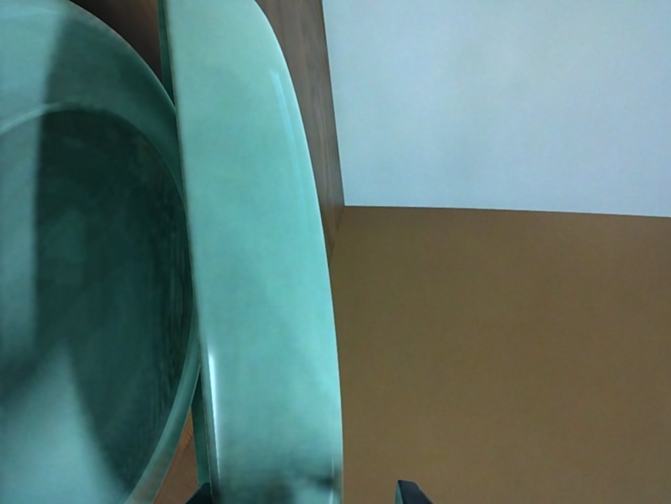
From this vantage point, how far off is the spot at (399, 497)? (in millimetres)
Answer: approx. 86 mm
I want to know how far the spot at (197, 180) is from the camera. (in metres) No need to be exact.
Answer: approx. 0.08 m
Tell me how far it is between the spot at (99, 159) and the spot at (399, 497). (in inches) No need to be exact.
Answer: approx. 5 in
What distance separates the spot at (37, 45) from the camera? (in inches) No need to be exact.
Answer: approx. 5 in
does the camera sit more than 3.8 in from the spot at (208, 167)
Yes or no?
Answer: no
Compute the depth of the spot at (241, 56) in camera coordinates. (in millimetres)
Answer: approx. 91 mm
